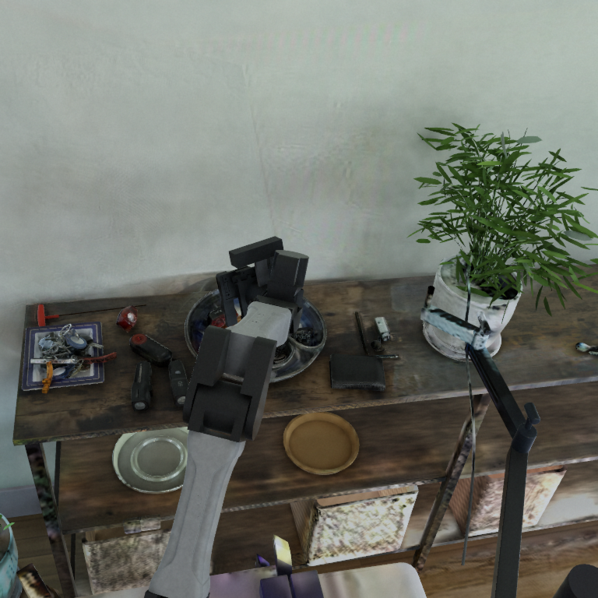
Estimate the camera's range to the wallet located at x=350, y=371.
A: 1.36 m
B: 0.47 m
C: 0.80 m
=> A
Quick sanity check: the black torch located at x=178, y=367 more than 0.92 m out from the camera?
A: Yes
B: No
=> A
Can you tell me whether the point at x=262, y=575 or the point at x=543, y=292 is closer to the camera?
A: the point at x=543, y=292
B: the point at x=262, y=575
=> B
Out of the point at x=436, y=332 and the point at x=452, y=420, which one is the farther away?
A: the point at x=452, y=420
B: the point at x=436, y=332
=> A
